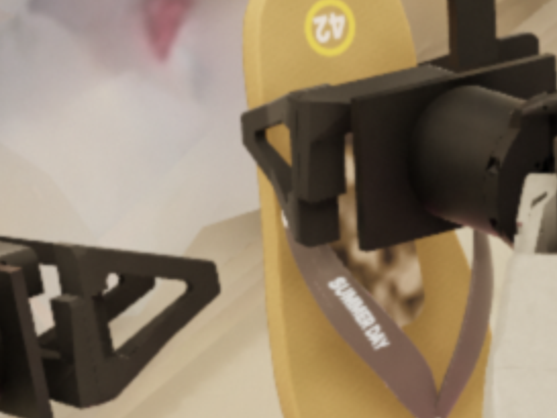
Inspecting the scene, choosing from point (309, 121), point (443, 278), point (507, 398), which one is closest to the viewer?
point (507, 398)

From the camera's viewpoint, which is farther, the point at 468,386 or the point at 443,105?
the point at 468,386

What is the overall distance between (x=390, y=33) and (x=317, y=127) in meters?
0.113

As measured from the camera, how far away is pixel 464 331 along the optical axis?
1.687 meters

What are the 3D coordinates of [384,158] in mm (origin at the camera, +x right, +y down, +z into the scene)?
(44, -21, 1604)

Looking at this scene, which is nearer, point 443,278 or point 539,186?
point 539,186

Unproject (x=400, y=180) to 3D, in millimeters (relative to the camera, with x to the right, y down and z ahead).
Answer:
(51, -12, 1612)

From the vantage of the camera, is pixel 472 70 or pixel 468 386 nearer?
pixel 472 70

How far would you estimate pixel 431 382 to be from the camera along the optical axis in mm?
1694

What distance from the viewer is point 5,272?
1.587 m

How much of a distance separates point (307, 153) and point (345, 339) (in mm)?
100

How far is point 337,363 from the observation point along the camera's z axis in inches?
66.96

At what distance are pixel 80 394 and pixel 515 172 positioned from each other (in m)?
0.203

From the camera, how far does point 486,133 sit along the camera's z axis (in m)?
1.575

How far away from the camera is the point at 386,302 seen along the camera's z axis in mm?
1711

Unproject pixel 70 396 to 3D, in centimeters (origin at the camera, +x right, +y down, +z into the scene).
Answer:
(-8.6, 7.7, 160.5)

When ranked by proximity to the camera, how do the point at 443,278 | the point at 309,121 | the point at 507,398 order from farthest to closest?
the point at 443,278
the point at 309,121
the point at 507,398

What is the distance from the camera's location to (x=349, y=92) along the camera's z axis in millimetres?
1613

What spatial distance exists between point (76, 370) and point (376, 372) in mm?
147

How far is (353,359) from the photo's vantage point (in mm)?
1705

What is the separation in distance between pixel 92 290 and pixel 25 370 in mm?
43

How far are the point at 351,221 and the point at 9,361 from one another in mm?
180

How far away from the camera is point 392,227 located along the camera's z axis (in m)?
1.614
